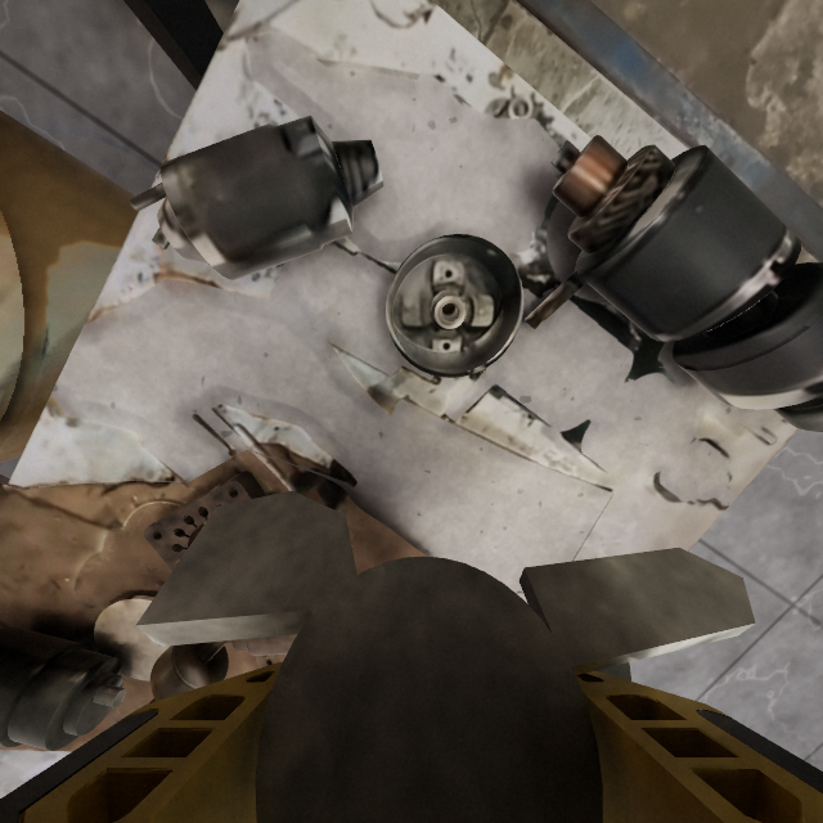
Prompt: How far away along the pointing direction is the dark grey cylinder located at column 219, row 193 from the gripper fingertips? Use a full sentence.
Response: In the gripper's forward direction, the gap from the tips to the dark grey cylinder located at column 219, row 193 measures 4.2 centimeters.

Prompt: What planar move lines the claw up with the dark grey cylinder located at column 219, row 193, no forward motion? Use a full sentence.
Response: The in-plane displacement between the gripper axis and the dark grey cylinder located at column 219, row 193 amounts to 8.1 centimeters to the left and 16.6 centimeters up.

Prompt: can u tell if the motor armature assembly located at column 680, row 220 is left or right of gripper
Use a full sentence.
Response: With respect to the fingers, the motor armature assembly is located on the right.

Prompt: Sideways and up-down adjustment to point the claw at the round metal cup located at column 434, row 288? Use a full sentence.
Response: Relative to where the gripper currently aims, the round metal cup lies 0.9 centimeters to the right and 14.6 centimeters up.

Prompt: How far forward until the jaws are level with the motor armature assembly? Use a full sentence.
Response: Along the tool axis, the motor armature assembly sits beyond the tool tip by 3.6 centimeters.

Prompt: Range to the round metal cup? Tell me briefly.
Response: The round metal cup sits 18.2 centimeters from the camera.

